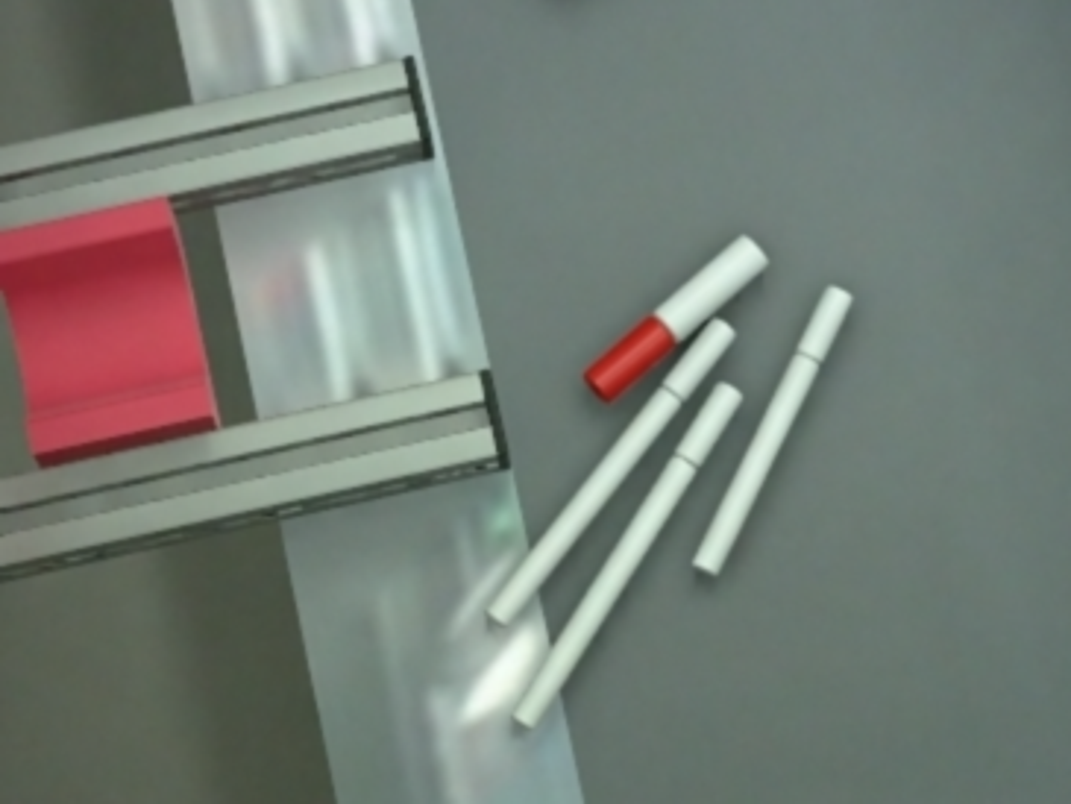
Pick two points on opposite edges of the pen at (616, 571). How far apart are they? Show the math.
Real size ~ 13.3 cm
Edges: (521, 724), (732, 387)
Size in pixels = sqrt((732 - 521)**2 + (724 - 387)**2) = 398 px
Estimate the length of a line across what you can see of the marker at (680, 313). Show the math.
Real size ~ 7.5 cm
Edges: (593, 391), (758, 246)
Size in pixels = sqrt((758 - 593)**2 + (391 - 246)**2) = 220 px
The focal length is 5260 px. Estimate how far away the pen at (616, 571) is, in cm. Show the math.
Distance = focal length * real size / size in pixels = 5260 * 13.3 / 398 = 175.8 cm
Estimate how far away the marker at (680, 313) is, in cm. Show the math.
Distance = focal length * real size / size in pixels = 5260 * 7.5 / 220 = 179.3 cm
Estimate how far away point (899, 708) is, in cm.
175.5
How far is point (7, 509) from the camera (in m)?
1.736
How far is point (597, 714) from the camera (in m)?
1.753
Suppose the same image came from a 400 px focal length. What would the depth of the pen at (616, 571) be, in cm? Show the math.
Distance = focal length * real size / size in pixels = 400 * 13.3 / 398 = 13.4 cm
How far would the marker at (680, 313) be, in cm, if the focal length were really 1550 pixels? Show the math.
Distance = focal length * real size / size in pixels = 1550 * 7.5 / 220 = 52.8 cm
